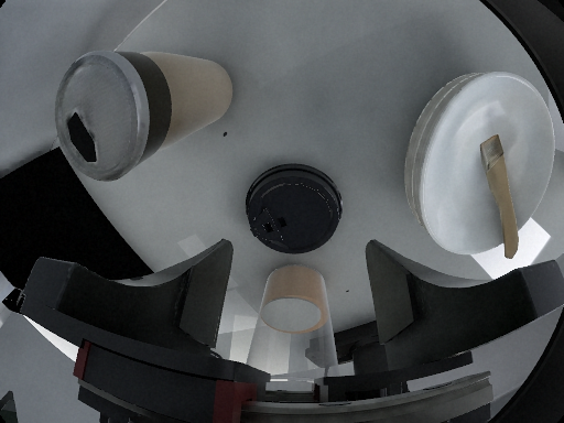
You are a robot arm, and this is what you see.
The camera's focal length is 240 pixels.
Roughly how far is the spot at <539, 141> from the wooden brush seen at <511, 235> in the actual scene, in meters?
0.090 meters
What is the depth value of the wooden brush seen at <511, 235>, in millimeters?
I'd estimate 147 millimeters.
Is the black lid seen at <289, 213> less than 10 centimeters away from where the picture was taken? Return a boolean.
False
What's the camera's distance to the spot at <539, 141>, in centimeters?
It's 11.5 centimeters away.
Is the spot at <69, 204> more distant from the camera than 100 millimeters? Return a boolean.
True
